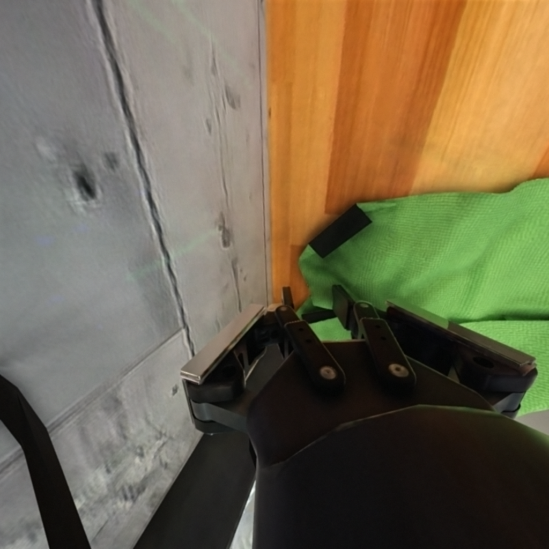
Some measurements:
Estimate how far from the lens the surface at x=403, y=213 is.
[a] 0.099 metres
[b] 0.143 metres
[b]

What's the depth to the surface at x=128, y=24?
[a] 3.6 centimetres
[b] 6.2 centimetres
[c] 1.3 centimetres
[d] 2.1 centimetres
[b]

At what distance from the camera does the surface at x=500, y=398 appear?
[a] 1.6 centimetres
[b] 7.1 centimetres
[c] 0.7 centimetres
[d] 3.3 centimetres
[b]

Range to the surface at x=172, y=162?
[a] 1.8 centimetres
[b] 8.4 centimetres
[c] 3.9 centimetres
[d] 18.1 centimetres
[b]

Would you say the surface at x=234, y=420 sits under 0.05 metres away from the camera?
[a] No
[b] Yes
[a]

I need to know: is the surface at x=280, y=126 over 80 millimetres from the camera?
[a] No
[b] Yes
[b]

